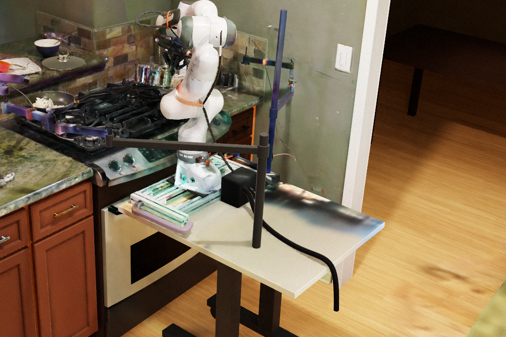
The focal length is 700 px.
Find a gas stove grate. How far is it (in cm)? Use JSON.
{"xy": [142, 110], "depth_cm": 317.8}
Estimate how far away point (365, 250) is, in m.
4.003
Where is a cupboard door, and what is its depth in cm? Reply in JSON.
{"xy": [76, 297], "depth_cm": 285.6}
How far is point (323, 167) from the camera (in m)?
3.491
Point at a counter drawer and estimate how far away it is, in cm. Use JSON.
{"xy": [58, 205], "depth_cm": 263.5}
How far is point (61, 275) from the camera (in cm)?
275.0
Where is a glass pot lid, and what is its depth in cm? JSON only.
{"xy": [54, 65], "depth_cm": 315.1}
